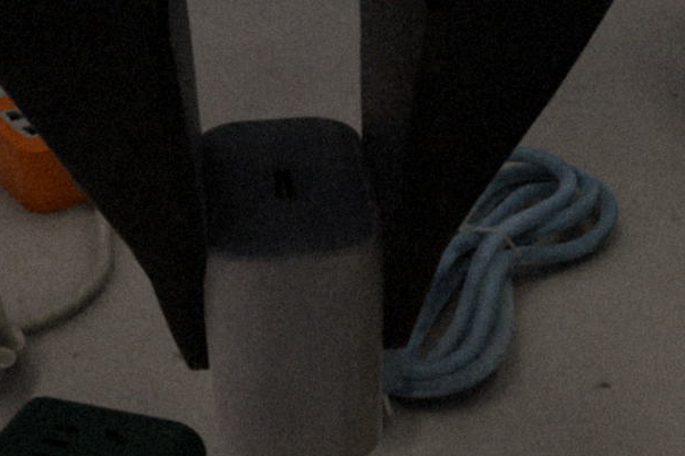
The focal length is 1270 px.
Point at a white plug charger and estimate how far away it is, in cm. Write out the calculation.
Location: (262, 245)
Opposite edges: (204, 299), (383, 298)
Span in the image = √((383 − 204)² + (299 − 298)²) = 179 px
True span ≈ 2.7 cm
Distance from the camera = focal length × true span ÷ span in the image = 1270 × 2.7 ÷ 179 = 19.2 cm
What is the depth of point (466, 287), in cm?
47.3
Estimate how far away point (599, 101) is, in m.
0.673
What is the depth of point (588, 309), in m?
0.504
